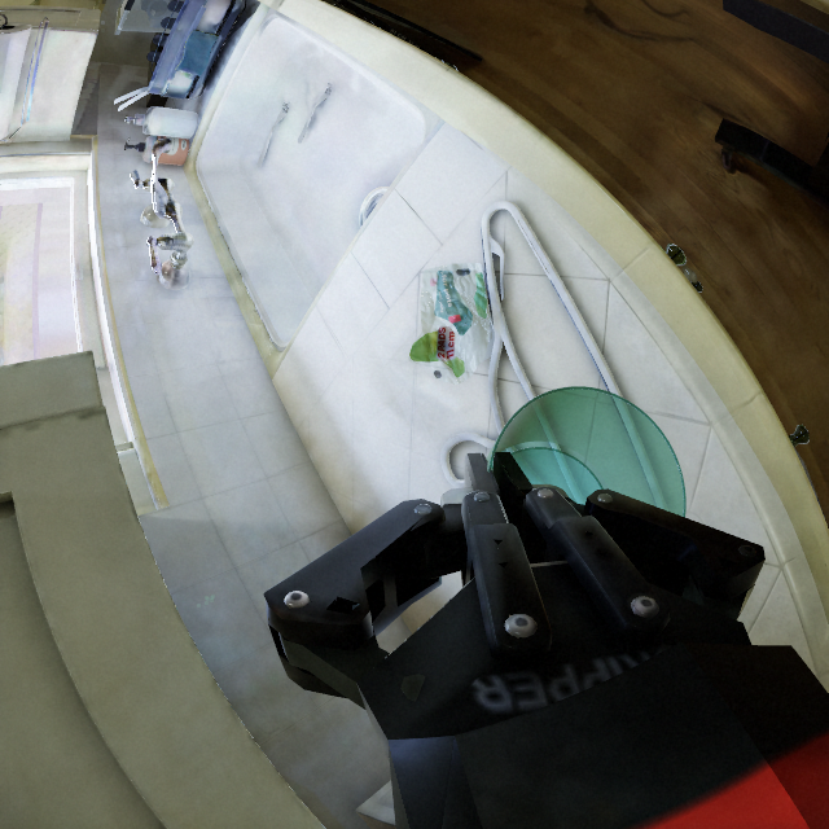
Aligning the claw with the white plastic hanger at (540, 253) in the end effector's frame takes 3.7in to the right and 4.5in up.
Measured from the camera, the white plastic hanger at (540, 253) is 13.9in away.
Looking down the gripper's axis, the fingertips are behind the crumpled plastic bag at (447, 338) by 10.4in.
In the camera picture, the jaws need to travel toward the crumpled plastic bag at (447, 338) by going up.
